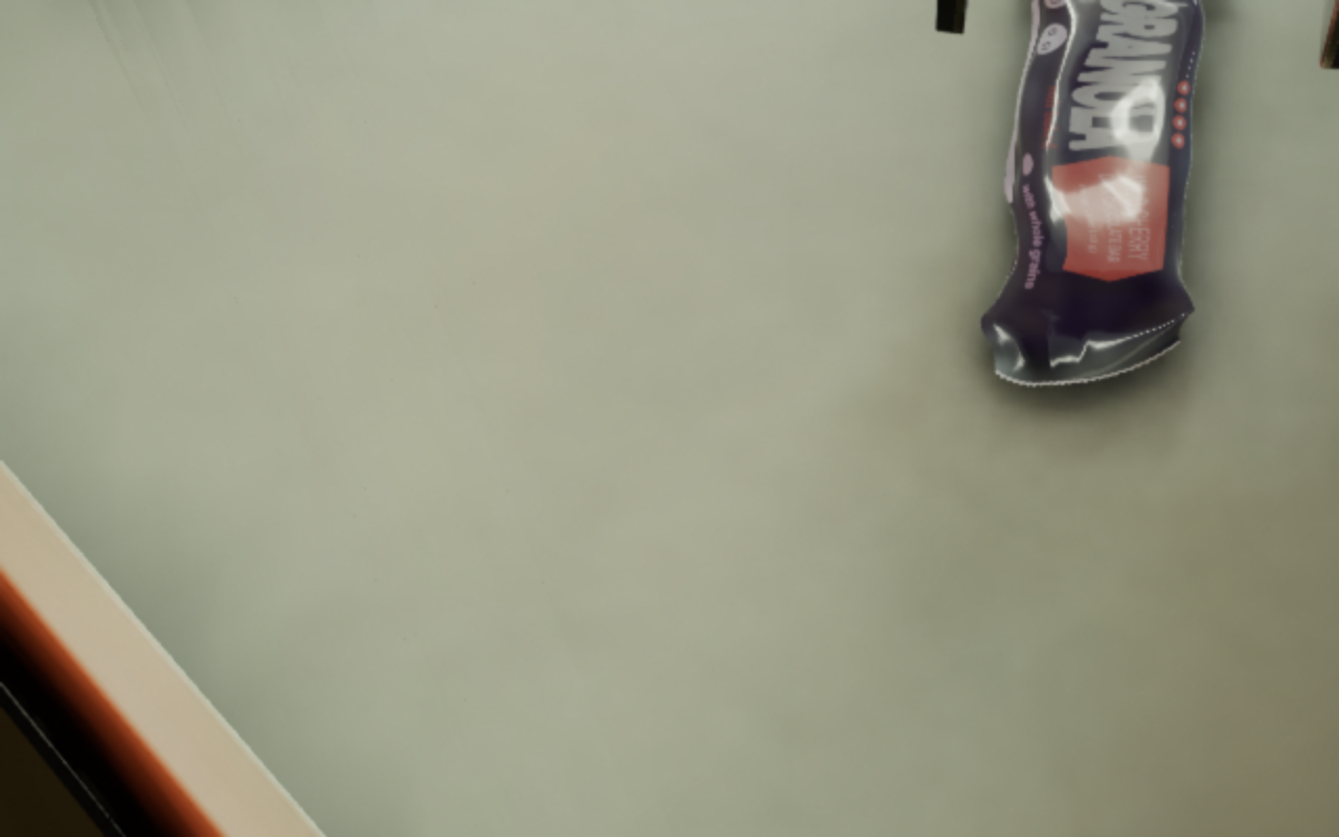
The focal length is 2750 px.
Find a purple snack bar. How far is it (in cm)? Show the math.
Pixel: (1132, 296)
Edges: (1004, 189), (1186, 196)
Apparent size = sqrt((1186 - 1004)**2 + (196 - 189)**2) = 182 px
Real size ~ 4.6 cm
Distance = focal length * real size / apparent size = 2750 * 4.6 / 182 = 69.5 cm
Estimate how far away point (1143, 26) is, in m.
0.715
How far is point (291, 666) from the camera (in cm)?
63.5
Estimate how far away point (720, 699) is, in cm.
62.5
